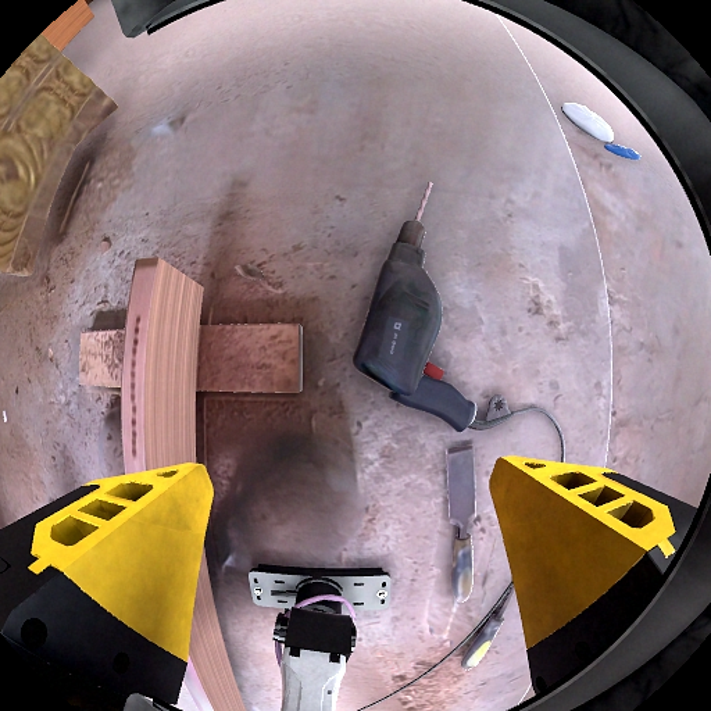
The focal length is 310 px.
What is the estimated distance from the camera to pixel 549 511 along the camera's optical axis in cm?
6.1

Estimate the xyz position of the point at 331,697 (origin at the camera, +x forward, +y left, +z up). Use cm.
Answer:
(15.2, 2.1, -30.3)

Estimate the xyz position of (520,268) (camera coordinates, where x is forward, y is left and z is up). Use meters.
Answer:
(0.413, -0.250, 0.132)

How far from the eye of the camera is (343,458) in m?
0.384

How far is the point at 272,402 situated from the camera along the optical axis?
0.385 metres

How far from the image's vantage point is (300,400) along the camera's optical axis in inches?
15.22

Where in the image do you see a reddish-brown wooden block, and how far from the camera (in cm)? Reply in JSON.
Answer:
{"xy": [247, 349], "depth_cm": 35.8}

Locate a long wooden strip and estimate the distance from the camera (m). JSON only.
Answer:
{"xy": [164, 418], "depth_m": 0.275}

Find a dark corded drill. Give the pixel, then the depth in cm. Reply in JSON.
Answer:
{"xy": [415, 311], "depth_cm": 33.9}

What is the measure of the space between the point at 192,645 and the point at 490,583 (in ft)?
1.498

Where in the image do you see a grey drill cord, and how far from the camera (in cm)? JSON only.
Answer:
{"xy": [506, 415], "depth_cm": 38.4}

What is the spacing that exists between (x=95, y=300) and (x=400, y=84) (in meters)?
0.669

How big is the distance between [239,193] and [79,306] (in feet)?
1.104

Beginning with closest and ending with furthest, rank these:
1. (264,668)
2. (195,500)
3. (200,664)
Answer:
(195,500) → (200,664) → (264,668)

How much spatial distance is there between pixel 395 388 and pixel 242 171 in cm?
39.4

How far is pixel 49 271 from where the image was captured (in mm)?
377

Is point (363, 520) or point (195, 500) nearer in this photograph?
point (195, 500)

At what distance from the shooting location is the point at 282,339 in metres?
0.361

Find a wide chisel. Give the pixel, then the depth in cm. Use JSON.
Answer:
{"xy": [460, 472], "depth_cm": 37.9}

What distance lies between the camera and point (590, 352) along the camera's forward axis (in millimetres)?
411

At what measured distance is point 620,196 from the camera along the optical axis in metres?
0.489

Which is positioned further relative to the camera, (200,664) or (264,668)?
(264,668)
